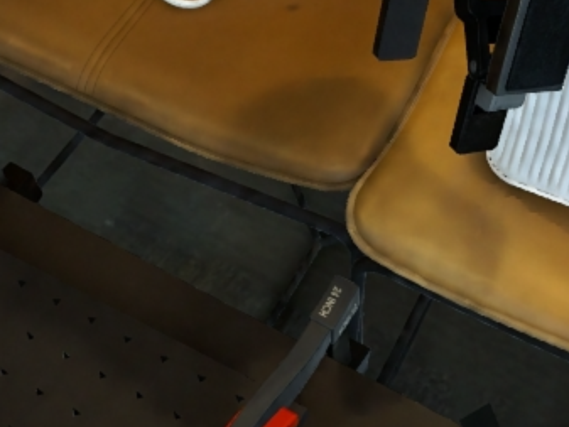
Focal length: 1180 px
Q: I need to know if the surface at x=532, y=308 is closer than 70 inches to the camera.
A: yes
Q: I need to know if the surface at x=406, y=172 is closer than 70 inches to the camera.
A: yes
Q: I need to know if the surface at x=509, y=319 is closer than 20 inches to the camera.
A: no
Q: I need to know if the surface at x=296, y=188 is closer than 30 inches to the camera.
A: no
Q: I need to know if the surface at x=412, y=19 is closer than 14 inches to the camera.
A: no
